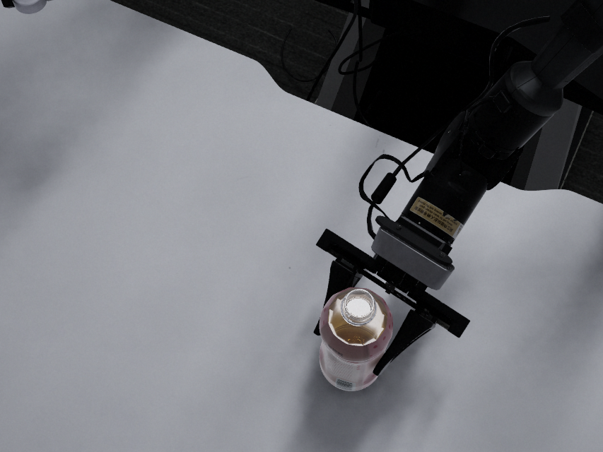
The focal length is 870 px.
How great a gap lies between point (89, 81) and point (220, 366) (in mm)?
405

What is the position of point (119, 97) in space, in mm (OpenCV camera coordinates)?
(-225, -158, 1076)

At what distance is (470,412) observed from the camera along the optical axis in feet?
2.98

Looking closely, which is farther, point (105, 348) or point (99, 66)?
point (99, 66)

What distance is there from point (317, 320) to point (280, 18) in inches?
48.09

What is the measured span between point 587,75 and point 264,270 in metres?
0.45

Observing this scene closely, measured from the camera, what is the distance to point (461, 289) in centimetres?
96.4

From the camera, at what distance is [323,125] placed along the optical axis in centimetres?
105.4

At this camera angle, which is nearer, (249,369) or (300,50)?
(249,369)

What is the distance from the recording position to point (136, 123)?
106.1cm

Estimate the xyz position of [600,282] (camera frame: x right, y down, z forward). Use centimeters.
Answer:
(33.4, 6.3, 96.4)

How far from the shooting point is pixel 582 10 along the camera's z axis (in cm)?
69.2

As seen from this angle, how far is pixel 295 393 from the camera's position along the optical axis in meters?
0.92

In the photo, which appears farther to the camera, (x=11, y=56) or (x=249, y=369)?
(x=11, y=56)

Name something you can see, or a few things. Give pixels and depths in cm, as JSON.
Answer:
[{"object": "pink tea bottle", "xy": [365, 313], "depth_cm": 75.5}]

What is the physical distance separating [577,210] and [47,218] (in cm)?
61.3

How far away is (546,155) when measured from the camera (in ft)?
4.89

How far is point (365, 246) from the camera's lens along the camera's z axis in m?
0.99
